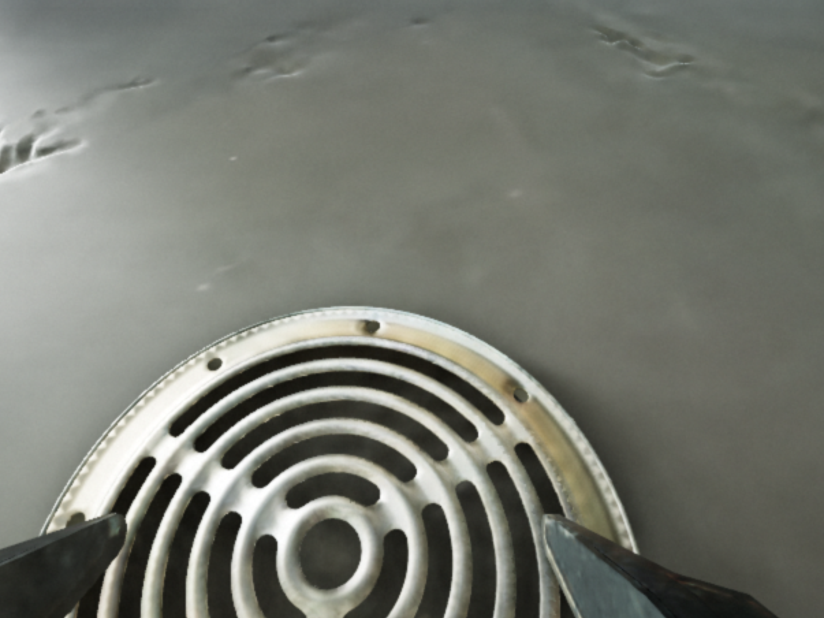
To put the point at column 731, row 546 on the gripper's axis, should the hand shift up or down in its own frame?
down

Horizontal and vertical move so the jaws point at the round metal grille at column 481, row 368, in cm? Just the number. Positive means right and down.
(3.9, -2.6)

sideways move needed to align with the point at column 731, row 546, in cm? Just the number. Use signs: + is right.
10.7

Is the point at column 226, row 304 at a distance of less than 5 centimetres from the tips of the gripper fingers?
no

